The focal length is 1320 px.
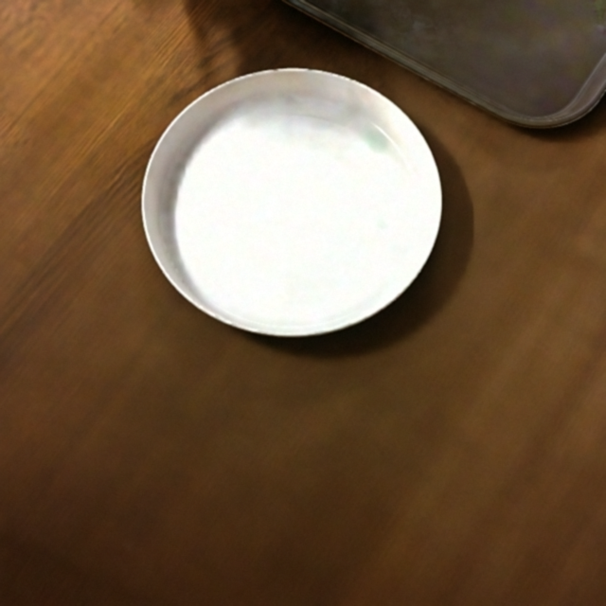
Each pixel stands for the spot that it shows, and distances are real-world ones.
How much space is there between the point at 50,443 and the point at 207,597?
131 millimetres

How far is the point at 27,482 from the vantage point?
2.517ft

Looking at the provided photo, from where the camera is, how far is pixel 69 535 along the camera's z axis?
755mm

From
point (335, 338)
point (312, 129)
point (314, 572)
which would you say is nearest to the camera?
point (314, 572)

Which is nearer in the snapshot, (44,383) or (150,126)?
(44,383)

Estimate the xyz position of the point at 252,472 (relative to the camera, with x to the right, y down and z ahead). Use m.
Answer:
(-0.030, 0.099, 0.769)

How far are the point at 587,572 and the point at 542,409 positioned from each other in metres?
0.10

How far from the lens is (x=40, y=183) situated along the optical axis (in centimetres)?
84.3

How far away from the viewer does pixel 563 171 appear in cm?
84.6

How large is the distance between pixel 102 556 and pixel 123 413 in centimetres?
8.5

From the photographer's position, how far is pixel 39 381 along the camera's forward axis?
791mm

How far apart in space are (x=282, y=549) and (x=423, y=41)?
13.88 inches

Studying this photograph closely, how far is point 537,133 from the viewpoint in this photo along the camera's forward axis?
0.86 meters

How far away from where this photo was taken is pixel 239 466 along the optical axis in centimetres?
77.1

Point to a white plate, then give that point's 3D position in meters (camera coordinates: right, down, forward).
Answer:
(360,191), at (0.036, -0.070, 0.836)

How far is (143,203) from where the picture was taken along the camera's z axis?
2.659ft

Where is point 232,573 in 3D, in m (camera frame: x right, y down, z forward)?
(-0.040, 0.153, 0.747)

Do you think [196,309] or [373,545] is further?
[196,309]
